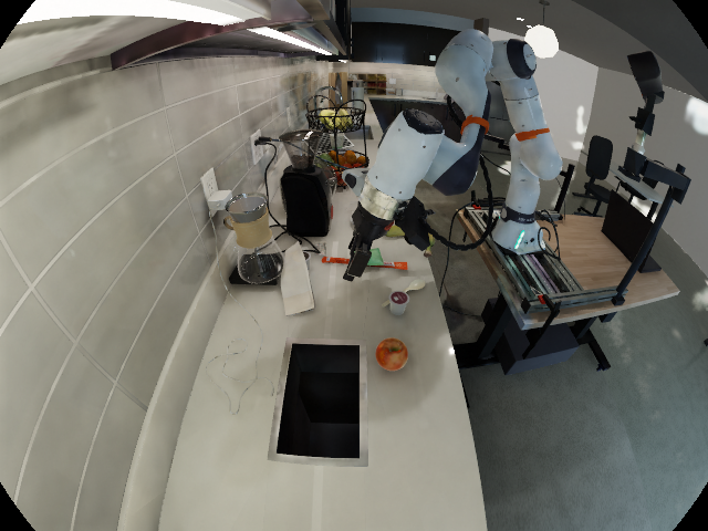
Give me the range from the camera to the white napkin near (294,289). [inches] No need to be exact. I'd say 29 in.
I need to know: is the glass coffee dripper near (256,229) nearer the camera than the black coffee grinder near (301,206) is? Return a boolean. true
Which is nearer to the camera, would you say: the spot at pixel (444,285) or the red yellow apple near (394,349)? Closer: the red yellow apple near (394,349)
